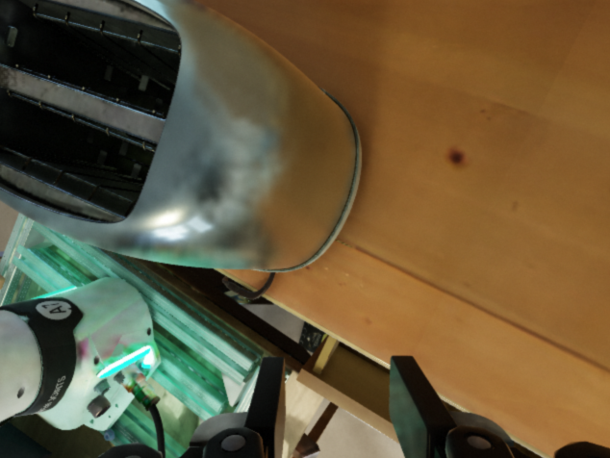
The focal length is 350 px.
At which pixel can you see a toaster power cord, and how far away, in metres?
(262, 292), 0.321 metres

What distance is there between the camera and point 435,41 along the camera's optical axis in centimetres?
29.5

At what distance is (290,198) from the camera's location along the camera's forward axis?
18.9 centimetres

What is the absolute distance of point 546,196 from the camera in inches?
10.63

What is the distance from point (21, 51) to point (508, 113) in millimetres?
352

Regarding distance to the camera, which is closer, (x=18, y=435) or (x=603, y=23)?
(x=603, y=23)

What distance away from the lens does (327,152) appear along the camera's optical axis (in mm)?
211

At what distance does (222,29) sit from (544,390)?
13.01 inches

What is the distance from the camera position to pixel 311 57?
32.6 centimetres

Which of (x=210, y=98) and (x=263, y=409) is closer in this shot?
(x=263, y=409)

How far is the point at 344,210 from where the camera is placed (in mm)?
273

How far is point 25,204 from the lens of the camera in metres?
0.173

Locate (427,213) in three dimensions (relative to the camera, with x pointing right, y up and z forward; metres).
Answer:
(0.105, 0.014, 0.294)

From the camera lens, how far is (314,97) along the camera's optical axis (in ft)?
0.650

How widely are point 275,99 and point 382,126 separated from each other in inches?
6.66

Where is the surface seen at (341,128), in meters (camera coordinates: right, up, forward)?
(0.025, 0.069, 0.235)

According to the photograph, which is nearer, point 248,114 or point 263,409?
point 263,409

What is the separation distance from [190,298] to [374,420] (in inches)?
11.83
